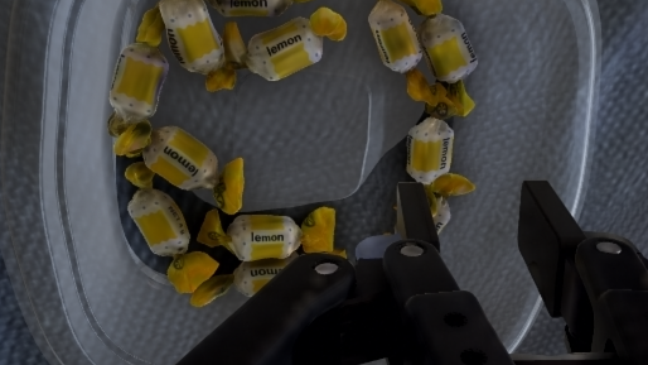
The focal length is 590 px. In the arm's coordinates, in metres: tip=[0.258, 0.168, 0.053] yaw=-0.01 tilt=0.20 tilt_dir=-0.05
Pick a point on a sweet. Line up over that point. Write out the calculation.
Sweet: pixel (168, 147)
Where the gripper would land: (410, 140)
Gap right in the image ≈ -0.088 m
Gap up in the image ≈ 0.006 m
Image right, in the arm's axes = (cos(yaw), sin(yaw)) = (cos(-0.01), sin(-0.01)) = (1.000, -0.010)
Image up, in the arm's axes = (-sin(yaw), cos(yaw)) = (0.010, 1.000)
Move = gap right × image right + gap up × image up = -0.088 × (1.000, -0.010) + 0.006 × (0.010, 1.000) = (-0.088, 0.007) m
New position = tip + move = (0.258, 0.168) + (-0.088, 0.007) = (0.170, 0.175) m
Length of the move = √((-0.088)² + 0.007²) = 0.088 m
Lined up already (within 0.02 m)? 0.088 ≥ 0.02, so no
